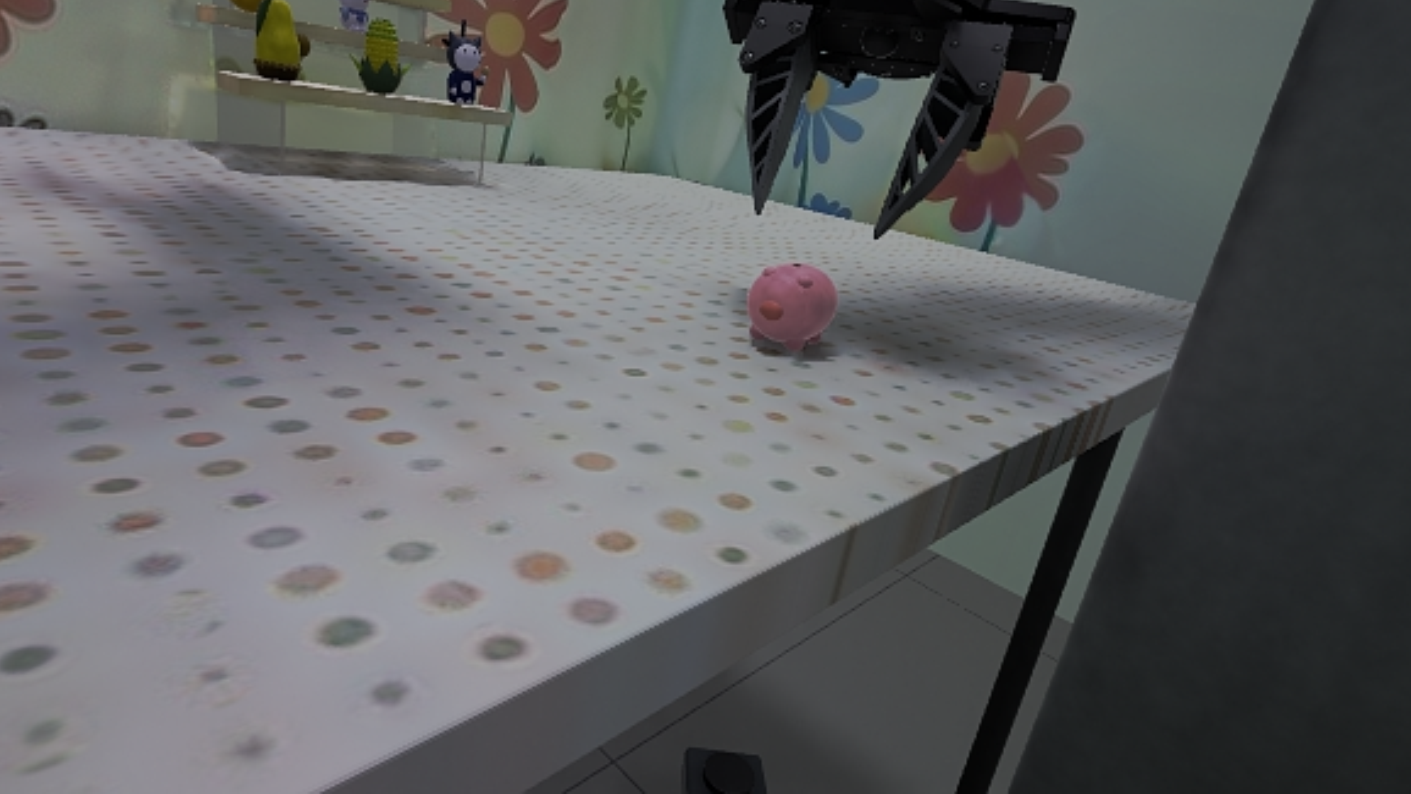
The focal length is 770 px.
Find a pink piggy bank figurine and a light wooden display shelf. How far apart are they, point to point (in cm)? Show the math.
Pink piggy bank figurine: at (799, 304), depth ≈ 28.7 cm
Light wooden display shelf: at (445, 123), depth ≈ 65.1 cm
Offset in the image plane ≈ 28.6 cm
Depth offset = 65.1 - 28.7 = 36.4 cm
Straight-line distance = sqrt(offset in the image plane^2 + depth offset^2) = sqrt(28.6^2 + 36.4^2) = 46.3 cm
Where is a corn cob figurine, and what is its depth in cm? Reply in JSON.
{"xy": [377, 40], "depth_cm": 54.5}
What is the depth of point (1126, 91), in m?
0.667
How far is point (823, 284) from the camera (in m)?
0.296
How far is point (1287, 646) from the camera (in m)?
0.161
